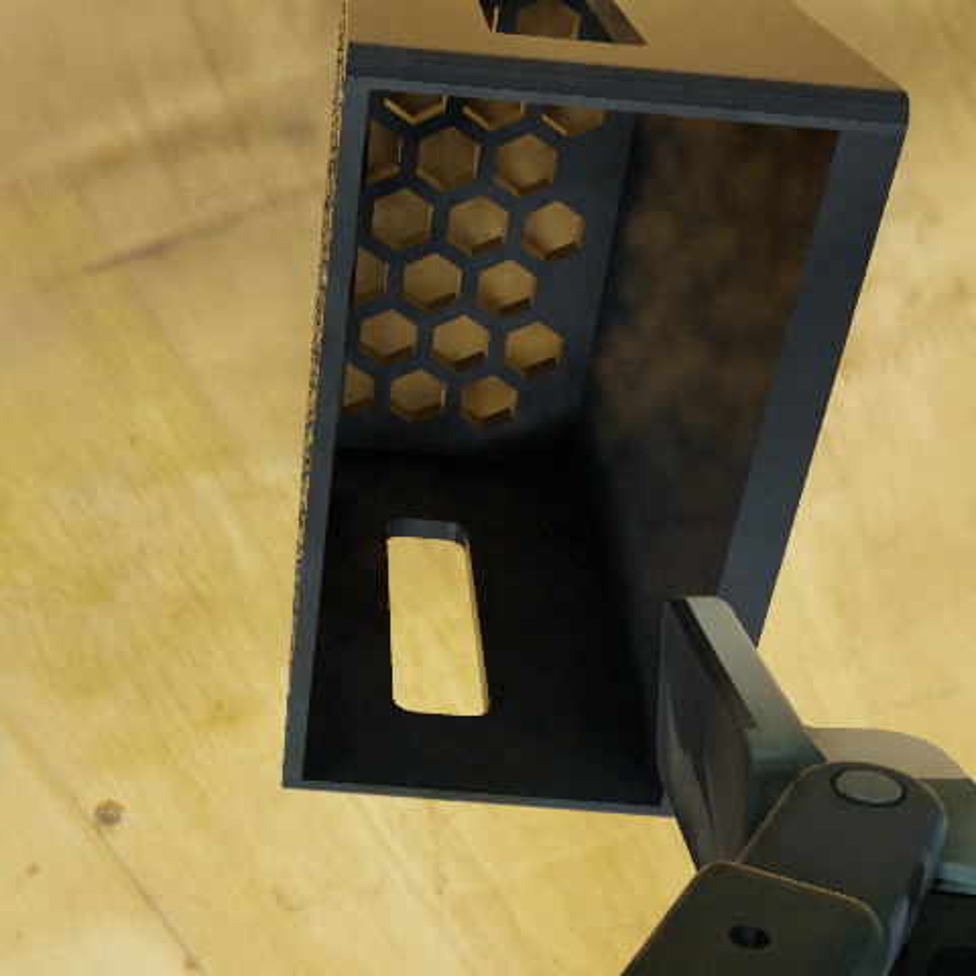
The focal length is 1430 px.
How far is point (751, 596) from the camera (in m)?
0.23
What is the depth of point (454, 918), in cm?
46.1
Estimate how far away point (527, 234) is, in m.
0.35
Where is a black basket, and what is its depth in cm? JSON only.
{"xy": [702, 214], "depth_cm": 26.2}
